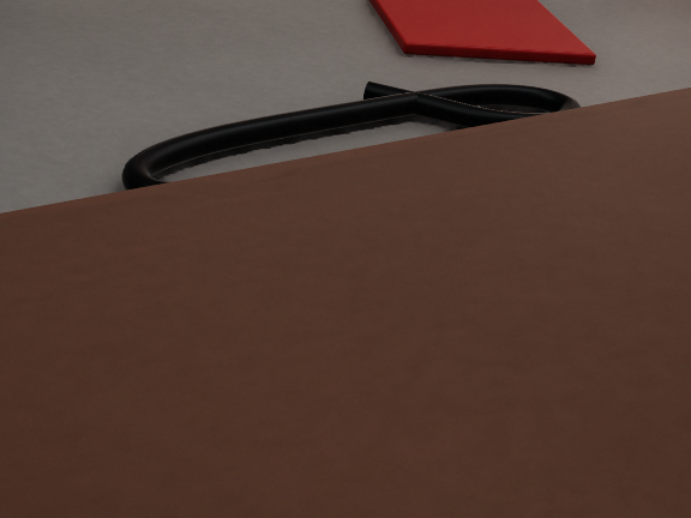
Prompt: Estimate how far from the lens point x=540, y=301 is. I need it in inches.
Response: approximately 10 inches

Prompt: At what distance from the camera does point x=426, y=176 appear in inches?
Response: approximately 11 inches

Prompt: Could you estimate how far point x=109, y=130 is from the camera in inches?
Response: approximately 13 inches

